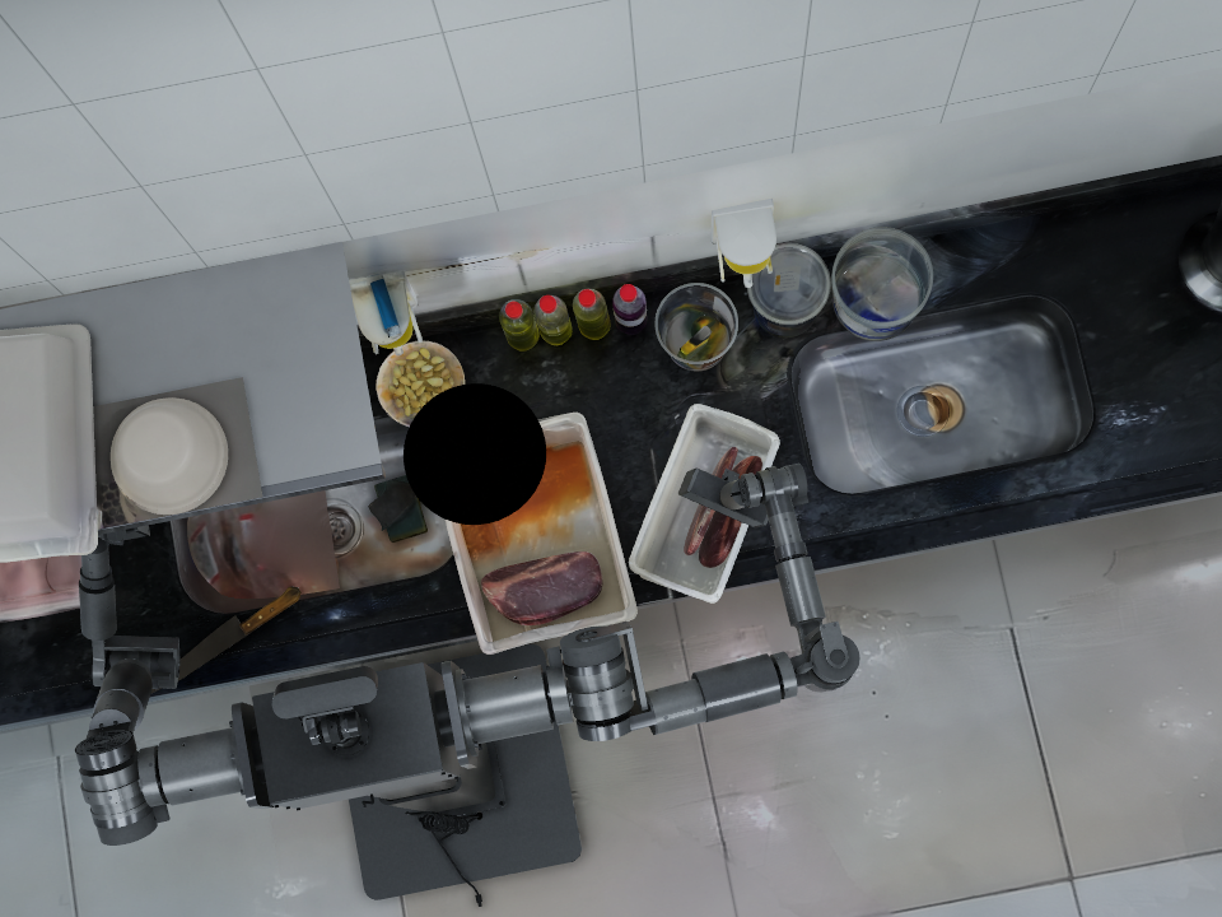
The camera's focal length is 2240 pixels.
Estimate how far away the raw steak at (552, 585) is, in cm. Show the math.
True size ≈ 21.0 cm
Endpoints: (489, 600), (601, 575)
Size in pixels = √((601 − 489)² + (600 − 575)²) = 115 px
Distance from the camera = focal length × true size ÷ size in pixels = 2240 × 21.0 ÷ 115 = 409.0 cm
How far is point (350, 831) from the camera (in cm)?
495.2
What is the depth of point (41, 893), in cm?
496.7
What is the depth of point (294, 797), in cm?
342.9
